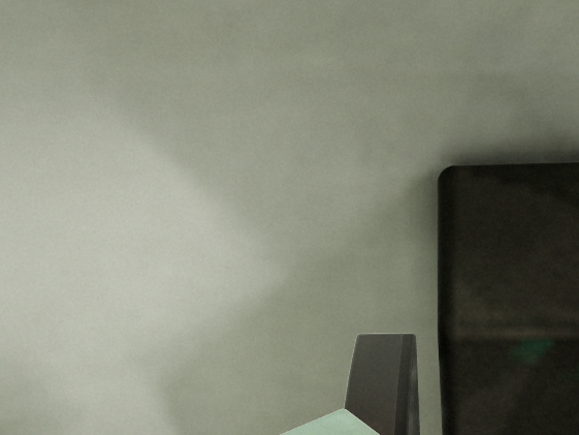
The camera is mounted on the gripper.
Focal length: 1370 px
Q1. Which of the two, the spot at (54, 255) or the spot at (513, 406), is further from the camera?
A1. The spot at (54, 255).

Q2. Camera distance of the spot at (424, 278)? I need it in m.
A2. 0.205 m.

Q3. camera to the spot at (432, 6) distance pls
I need it in m.
A3. 0.168 m.

Q4. What's the as-the-crow-flies distance from the spot at (554, 105) to the spot at (424, 278)? I need it in m.
A4. 0.039 m.

